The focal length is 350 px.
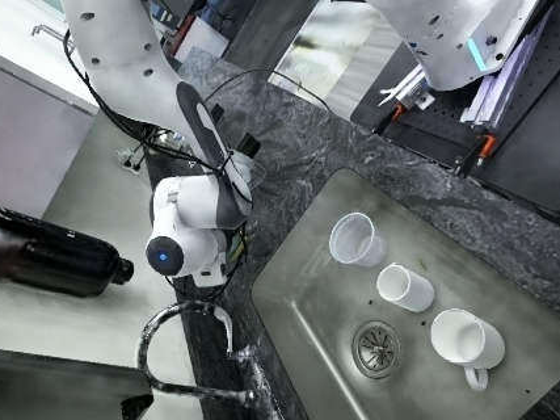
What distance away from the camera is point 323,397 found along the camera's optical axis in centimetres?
69.0

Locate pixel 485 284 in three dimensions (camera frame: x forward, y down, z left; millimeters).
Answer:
(624, 127, -353)

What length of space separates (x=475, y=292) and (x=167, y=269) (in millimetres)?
531

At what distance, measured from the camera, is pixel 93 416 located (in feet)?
1.045

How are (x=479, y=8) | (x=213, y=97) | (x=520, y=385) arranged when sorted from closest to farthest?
(x=520, y=385), (x=479, y=8), (x=213, y=97)

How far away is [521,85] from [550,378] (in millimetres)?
502

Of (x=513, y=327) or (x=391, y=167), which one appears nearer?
(x=513, y=327)

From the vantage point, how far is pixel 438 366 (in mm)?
630

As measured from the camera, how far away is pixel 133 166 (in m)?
1.528

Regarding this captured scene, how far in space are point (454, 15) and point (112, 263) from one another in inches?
30.66

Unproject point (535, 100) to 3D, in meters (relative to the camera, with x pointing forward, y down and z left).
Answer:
(0.652, -0.196, -0.456)

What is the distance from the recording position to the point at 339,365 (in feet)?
2.531

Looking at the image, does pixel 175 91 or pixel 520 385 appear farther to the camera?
pixel 520 385

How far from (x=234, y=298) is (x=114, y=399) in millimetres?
561

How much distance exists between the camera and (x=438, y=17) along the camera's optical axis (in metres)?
0.613

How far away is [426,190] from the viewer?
24.20 inches

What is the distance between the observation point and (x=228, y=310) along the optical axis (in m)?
0.904
